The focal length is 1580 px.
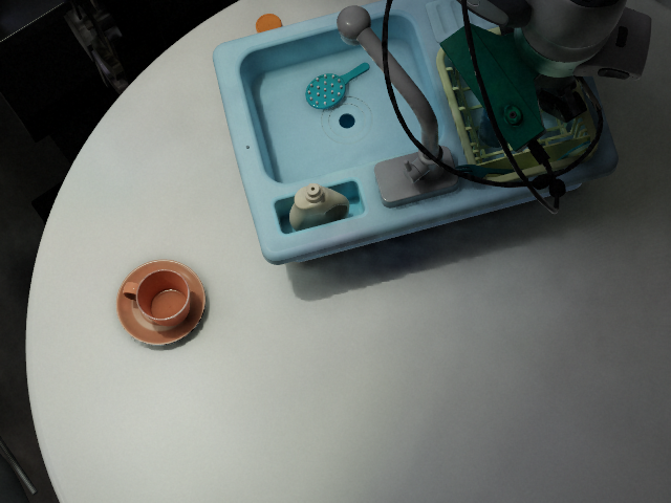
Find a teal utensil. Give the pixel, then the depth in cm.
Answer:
[323, 94], 178.5 cm

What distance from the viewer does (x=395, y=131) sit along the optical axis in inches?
69.63

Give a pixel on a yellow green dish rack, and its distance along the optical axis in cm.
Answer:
(457, 117), 169.5 cm

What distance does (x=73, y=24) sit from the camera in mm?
1931

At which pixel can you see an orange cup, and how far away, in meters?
(172,306), 1.748 meters

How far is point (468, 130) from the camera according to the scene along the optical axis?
1693 millimetres

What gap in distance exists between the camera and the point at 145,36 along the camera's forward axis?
100.77 inches

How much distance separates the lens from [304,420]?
1.698 metres

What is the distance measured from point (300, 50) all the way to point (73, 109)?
1209 millimetres

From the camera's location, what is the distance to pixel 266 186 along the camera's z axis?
1692 mm

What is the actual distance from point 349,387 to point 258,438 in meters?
0.113

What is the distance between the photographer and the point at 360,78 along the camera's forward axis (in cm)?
179.6

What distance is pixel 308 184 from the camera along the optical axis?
1.630 m

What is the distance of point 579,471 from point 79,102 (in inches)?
59.92

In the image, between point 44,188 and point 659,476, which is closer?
point 659,476

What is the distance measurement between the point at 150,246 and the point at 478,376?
399 millimetres

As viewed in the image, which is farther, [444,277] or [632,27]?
[444,277]

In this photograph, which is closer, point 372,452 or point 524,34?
point 524,34

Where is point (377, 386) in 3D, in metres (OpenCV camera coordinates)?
(0.046, 0.146, 1.705)

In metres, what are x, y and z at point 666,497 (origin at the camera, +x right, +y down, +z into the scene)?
(0.343, 0.255, 1.637)
